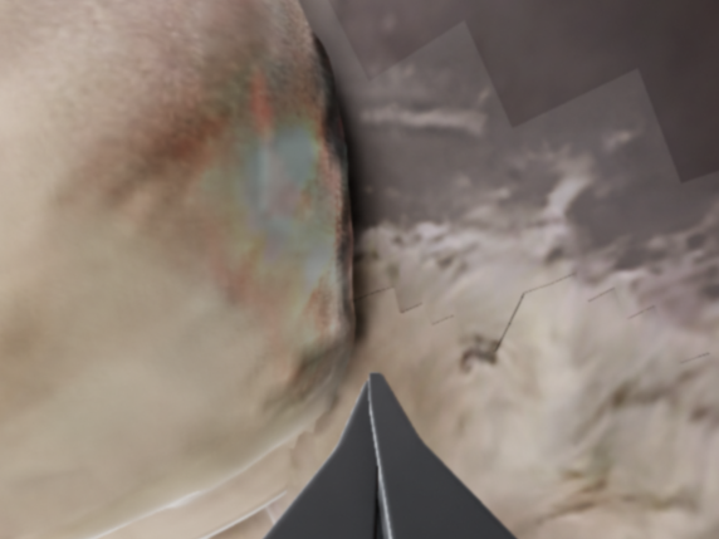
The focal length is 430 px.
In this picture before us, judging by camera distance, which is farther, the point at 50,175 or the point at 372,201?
the point at 372,201

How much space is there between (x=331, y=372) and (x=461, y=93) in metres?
0.096

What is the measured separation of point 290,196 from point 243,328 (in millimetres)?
37

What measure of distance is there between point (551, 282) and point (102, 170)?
0.396 ft

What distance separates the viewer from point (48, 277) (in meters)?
0.076

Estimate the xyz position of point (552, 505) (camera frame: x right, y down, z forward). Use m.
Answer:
(0.060, 0.072, 0.136)

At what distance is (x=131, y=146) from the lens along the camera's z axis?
0.077 metres

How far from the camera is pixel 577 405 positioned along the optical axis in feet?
0.414

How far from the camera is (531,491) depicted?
0.136m

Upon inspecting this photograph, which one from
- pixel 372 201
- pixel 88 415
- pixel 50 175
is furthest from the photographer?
pixel 372 201

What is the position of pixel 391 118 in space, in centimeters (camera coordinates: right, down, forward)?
(1.0, -4.8, 13.2)

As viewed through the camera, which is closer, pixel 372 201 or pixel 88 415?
pixel 88 415

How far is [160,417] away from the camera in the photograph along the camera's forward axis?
0.103 meters

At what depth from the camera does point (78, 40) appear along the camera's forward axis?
0.252 feet

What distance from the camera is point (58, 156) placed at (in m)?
0.070

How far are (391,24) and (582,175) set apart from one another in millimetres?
70

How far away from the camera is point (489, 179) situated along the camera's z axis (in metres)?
0.128

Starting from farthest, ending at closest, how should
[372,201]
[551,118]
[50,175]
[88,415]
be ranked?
[372,201] → [551,118] → [88,415] → [50,175]

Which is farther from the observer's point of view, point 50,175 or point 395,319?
point 395,319

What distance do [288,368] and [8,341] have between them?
0.209 ft

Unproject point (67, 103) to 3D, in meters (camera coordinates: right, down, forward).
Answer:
(-0.050, -0.028, 0.072)

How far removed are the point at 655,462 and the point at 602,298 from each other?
4.7 centimetres

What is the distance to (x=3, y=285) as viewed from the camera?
74 millimetres
